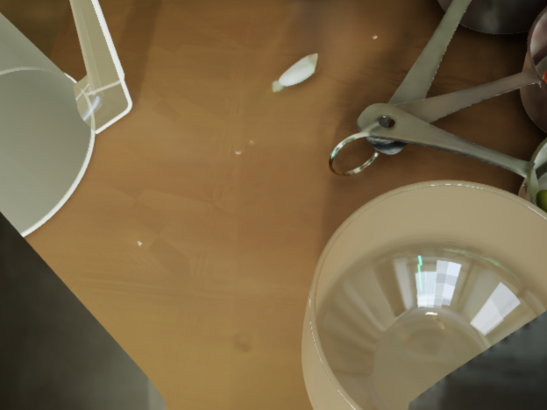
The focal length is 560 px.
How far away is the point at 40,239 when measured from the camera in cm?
30.5

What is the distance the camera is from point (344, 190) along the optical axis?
281mm

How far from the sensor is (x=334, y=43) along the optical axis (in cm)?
32.1

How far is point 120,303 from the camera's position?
279 millimetres

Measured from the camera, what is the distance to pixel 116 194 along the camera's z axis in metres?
0.31

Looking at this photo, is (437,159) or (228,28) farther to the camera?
(228,28)

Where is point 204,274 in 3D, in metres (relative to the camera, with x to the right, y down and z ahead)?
(-0.034, 0.034, 0.277)

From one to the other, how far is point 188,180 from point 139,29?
0.12 metres

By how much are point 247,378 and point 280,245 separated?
6.4cm

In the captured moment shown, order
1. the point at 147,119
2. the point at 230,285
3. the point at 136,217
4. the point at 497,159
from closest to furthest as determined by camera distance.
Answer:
the point at 497,159, the point at 230,285, the point at 136,217, the point at 147,119

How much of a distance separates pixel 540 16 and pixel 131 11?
241mm

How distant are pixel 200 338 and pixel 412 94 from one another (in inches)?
6.01

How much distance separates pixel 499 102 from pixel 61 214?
238mm

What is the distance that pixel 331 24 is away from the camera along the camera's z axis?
0.33 metres

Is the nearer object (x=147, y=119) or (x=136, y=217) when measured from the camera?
(x=136, y=217)

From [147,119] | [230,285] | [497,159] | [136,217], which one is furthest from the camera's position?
[147,119]

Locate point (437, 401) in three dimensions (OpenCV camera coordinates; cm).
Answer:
(2.2, 2.7, 7.7)

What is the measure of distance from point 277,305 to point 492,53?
17.1 cm

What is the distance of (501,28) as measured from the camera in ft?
0.96

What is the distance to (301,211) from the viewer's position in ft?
0.92

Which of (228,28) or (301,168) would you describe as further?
(228,28)

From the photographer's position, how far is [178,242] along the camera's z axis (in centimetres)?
28.7

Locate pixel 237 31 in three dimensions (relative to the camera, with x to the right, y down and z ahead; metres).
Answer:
(-0.021, -0.105, 0.340)
